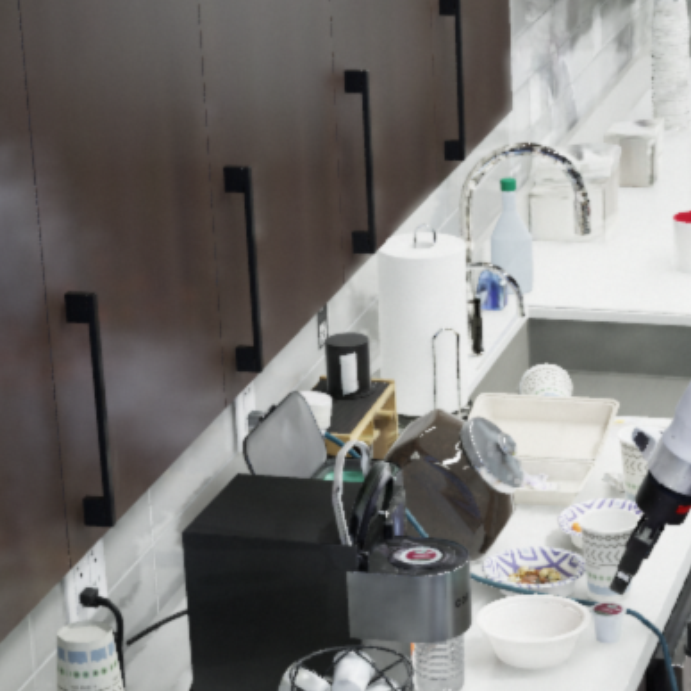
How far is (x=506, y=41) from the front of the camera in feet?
13.305

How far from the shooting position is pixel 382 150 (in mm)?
3461

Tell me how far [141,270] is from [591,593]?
140.6 cm

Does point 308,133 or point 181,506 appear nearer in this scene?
point 308,133

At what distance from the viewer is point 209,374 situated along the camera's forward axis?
9.450 ft

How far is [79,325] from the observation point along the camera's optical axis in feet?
8.312

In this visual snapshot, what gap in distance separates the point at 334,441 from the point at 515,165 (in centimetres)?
171.6

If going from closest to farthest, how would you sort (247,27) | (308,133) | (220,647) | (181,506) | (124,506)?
(124,506)
(247,27)
(308,133)
(220,647)
(181,506)

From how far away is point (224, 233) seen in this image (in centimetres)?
290.3

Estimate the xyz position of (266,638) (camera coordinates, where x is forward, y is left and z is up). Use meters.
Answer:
(3.374, 0.097, -0.359)

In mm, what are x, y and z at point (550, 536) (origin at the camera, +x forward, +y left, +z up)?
(4132, -309, -288)

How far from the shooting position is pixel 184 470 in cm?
376.0

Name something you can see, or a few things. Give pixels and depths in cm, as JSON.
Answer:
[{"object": "dish soap", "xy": [506, 231], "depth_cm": 522.5}, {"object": "coffee maker", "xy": [329, 579], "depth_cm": 332.0}]

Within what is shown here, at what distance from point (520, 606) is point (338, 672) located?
27.10 inches

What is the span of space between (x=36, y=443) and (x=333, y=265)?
2.915 ft

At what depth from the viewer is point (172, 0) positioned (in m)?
2.724

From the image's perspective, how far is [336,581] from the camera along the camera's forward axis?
331.7 centimetres

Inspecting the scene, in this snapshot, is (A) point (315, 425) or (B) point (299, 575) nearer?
(B) point (299, 575)
